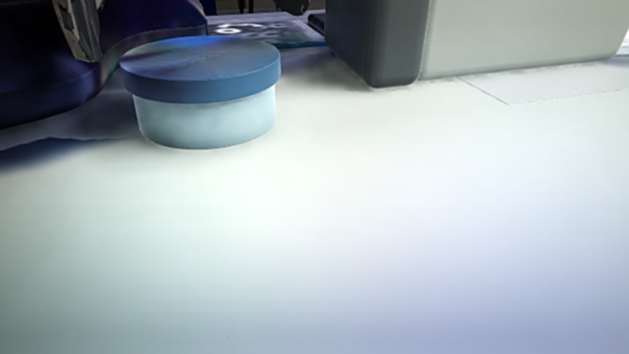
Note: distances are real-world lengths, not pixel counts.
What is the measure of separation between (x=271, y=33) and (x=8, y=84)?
20.6 cm

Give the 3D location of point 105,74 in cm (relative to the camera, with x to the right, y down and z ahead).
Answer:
(-12.9, -6.3, 27.9)

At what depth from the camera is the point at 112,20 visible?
0.318 m

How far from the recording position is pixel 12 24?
0.227 meters

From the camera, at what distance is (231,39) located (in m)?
0.242

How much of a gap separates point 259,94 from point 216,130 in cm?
2.6

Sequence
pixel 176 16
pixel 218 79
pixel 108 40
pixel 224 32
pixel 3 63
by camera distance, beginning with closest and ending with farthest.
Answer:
1. pixel 218 79
2. pixel 3 63
3. pixel 108 40
4. pixel 176 16
5. pixel 224 32

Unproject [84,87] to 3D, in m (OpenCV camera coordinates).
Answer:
(-0.127, -0.049, 0.249)

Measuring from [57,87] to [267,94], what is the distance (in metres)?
0.111

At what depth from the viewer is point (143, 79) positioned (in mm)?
190

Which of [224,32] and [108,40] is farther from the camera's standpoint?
[224,32]

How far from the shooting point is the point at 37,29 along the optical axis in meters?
0.237

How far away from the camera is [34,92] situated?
22.5cm

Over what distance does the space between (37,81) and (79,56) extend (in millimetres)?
44

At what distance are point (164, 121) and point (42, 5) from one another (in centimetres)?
13.1

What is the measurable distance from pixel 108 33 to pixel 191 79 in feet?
0.511

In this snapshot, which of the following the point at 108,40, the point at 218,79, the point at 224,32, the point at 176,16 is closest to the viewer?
the point at 218,79

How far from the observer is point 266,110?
0.218 meters

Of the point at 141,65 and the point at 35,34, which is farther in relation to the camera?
the point at 35,34

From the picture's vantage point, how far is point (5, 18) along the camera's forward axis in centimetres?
22.7

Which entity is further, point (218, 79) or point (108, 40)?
point (108, 40)

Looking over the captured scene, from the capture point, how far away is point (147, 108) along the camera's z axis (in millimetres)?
202

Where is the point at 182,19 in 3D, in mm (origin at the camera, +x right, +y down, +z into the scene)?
(-102, -122, 350)
